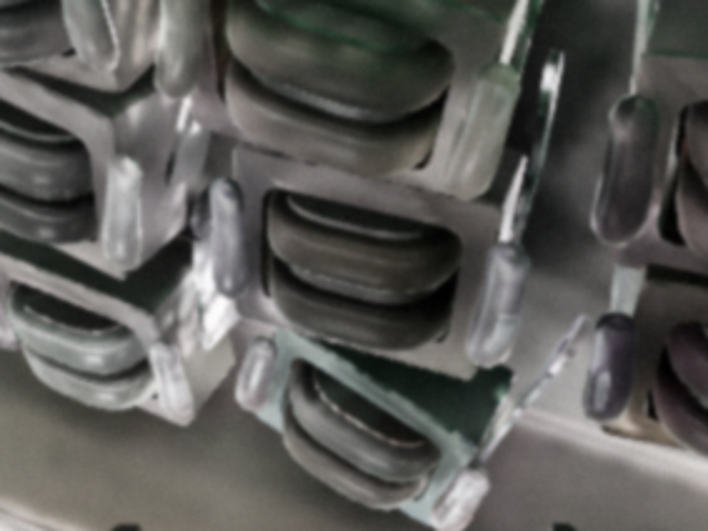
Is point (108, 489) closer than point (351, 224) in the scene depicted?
No

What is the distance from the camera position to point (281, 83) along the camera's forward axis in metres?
0.11

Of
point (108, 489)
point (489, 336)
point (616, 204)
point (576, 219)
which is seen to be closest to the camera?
point (616, 204)

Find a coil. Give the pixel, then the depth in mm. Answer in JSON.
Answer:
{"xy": [389, 434], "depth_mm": 150}

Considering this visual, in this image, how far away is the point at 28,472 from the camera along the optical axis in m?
0.18

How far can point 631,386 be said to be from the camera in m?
0.13

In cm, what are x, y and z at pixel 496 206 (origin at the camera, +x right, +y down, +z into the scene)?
(2.1, -0.9, 12.1)

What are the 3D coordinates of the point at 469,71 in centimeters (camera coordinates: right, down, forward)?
(1.5, -2.5, 10.6)

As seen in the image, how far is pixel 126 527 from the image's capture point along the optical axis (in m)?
0.12

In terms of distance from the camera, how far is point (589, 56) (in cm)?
12.9

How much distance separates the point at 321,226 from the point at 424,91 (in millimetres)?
30

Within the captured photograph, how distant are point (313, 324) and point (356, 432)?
0.03 metres

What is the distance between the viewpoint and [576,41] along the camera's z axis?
128 mm

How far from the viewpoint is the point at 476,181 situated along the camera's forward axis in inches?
4.48

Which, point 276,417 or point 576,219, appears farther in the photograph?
point 276,417

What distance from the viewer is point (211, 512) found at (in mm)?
172

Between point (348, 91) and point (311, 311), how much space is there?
4.2cm
